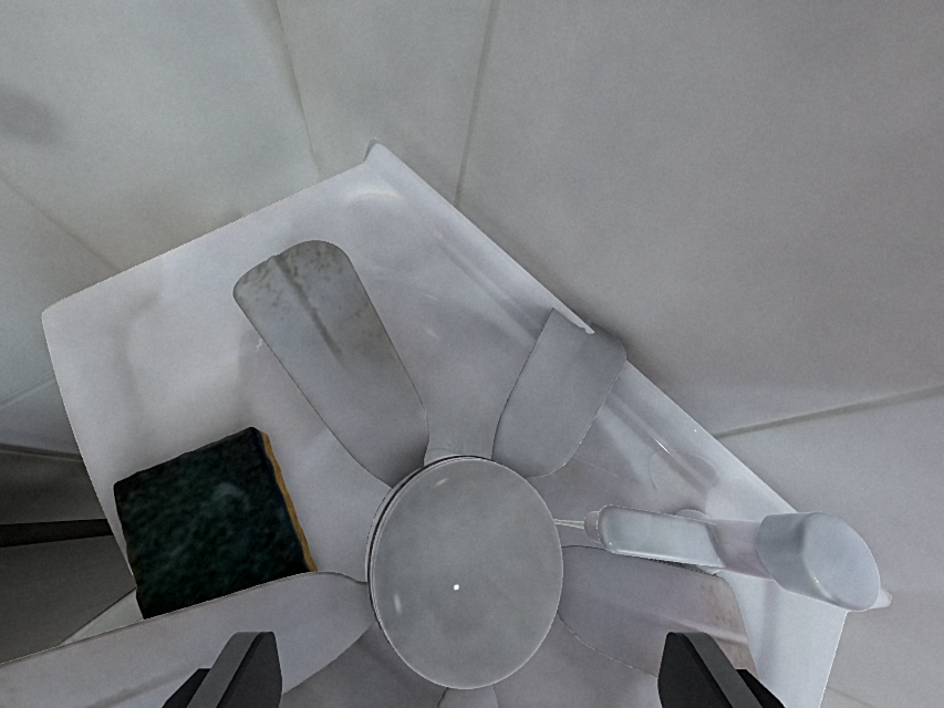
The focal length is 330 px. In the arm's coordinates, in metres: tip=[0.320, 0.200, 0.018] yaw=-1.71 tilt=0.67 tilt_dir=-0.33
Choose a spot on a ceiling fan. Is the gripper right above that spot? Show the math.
Ceiling fan: pixel (483, 526)
Going straight down, the gripper lands at: (441, 579)
Error right in the image ≈ 0.018 m
Error up in the image ≈ 0.019 m
Image right, in the arm's axes = (cos(yaw), sin(yaw)) = (cos(-1.71), sin(-1.71)) = (-0.139, -0.990)
Image up, in the arm's axes = (-sin(yaw), cos(yaw)) = (0.990, -0.139)
Move = error right × image right + error up × image up = 0.018 × (-0.139, -0.990) + 0.019 × (0.990, -0.139) = (0.016, -0.020) m
New position = tip + move = (0.320, 0.200) + (0.016, -0.020) = (0.336, 0.180) m
Length of the move = √(0.016² + (-0.020)²) = 0.026 m
Lined up (within 0.02 m)? 0.026 ≥ 0.02, so no
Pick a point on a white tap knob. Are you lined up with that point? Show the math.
White tap knob: pixel (808, 550)
Going straight down, the gripper lands at: (441, 579)
Error right in the image ≈ 0.170 m
Error up in the image ≈ 0.008 m
Image right, in the arm's axes = (cos(yaw), sin(yaw)) = (cos(-1.71), sin(-1.71)) = (-0.139, -0.990)
Image up, in the arm's axes = (-sin(yaw), cos(yaw)) = (0.990, -0.139)
Move = error right × image right + error up × image up = 0.170 × (-0.139, -0.990) + 0.008 × (0.990, -0.139) = (-0.016, -0.169) m
New position = tip + move = (0.320, 0.200) + (-0.016, -0.169) = (0.304, 0.031) m
Length of the move = √((-0.016)² + (-0.169)²) = 0.170 m
Lined up (within 0.02 m)? 0.170 ≥ 0.02, so no
